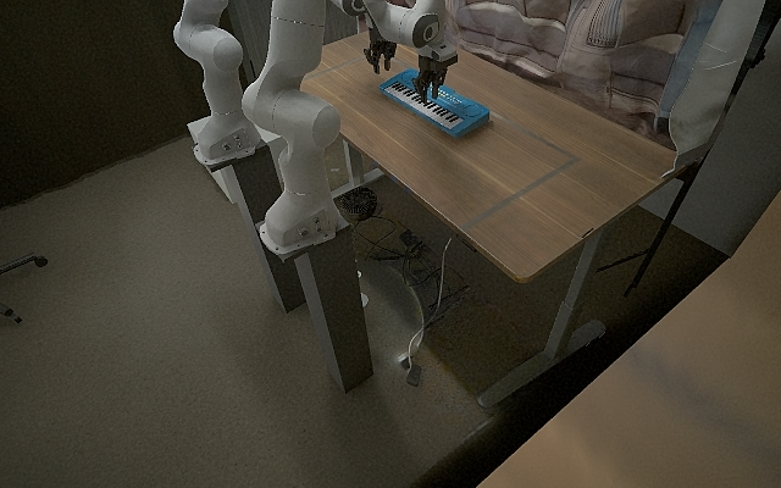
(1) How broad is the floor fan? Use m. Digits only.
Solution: 0.20
